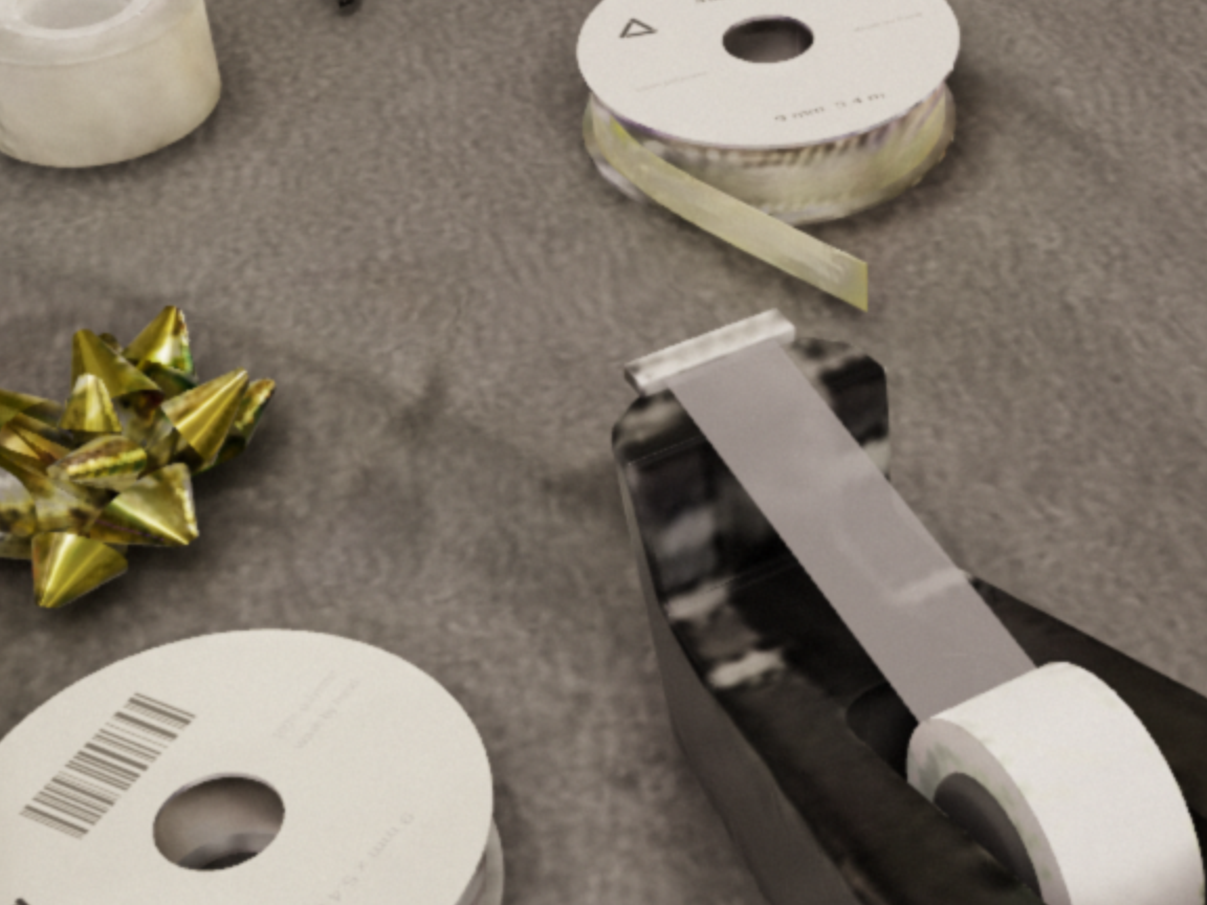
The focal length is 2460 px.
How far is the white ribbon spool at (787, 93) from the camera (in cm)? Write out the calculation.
Physical size ~ 8.4 cm
Edges: (599, 2), (937, 165)
Size in the image = sqrt((937 - 599)**2 + (165 - 2)**2) = 375 px
Distance from the camera = focal length * physical size / size in the image = 2460 * 8.4 / 375 = 55.1 cm
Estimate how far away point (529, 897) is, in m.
0.381
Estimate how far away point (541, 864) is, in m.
0.386
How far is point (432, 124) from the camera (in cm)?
54.6
